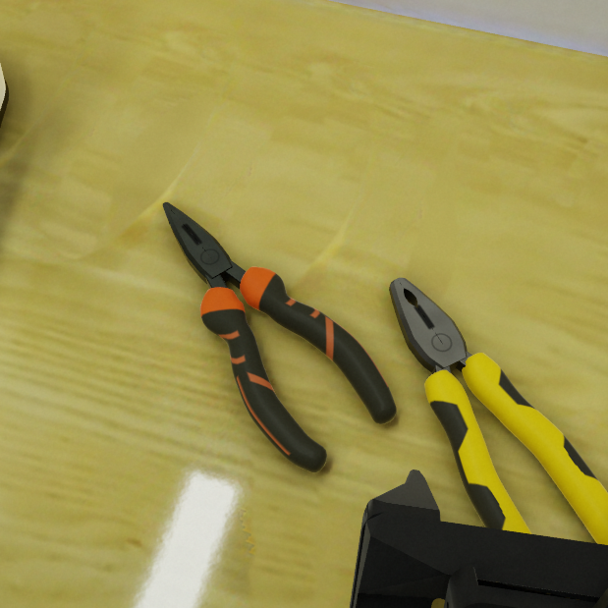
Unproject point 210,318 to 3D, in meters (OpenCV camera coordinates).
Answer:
(-0.045, 0.007, 0.312)

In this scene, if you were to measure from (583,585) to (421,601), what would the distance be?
42 millimetres

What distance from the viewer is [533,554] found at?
0.166 metres

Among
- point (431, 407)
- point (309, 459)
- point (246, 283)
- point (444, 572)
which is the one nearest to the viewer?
point (444, 572)

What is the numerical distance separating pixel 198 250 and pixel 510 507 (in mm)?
188

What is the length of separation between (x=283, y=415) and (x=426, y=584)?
0.420ft

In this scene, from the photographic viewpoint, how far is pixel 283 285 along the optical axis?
1.058 feet

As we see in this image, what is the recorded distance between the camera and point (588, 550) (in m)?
0.167

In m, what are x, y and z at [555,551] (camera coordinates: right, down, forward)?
(0.064, 0.063, 0.167)

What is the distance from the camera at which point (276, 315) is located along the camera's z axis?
0.314 m

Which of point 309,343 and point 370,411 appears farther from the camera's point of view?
point 309,343

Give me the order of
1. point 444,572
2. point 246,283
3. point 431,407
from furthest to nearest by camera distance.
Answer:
point 246,283, point 431,407, point 444,572

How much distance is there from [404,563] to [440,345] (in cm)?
15.4

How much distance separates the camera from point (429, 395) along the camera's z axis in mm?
295

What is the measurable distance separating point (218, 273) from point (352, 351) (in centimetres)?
7.9

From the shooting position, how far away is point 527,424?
0.932 ft

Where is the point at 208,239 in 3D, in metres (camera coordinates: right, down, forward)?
(-0.049, -0.033, 0.336)

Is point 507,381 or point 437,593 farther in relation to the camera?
point 507,381

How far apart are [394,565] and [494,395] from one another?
14.4 centimetres

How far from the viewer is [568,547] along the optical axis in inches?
6.61

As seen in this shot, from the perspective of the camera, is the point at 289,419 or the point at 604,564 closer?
the point at 604,564

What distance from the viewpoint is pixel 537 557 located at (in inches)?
6.49

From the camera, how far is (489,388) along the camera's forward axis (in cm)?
29.3
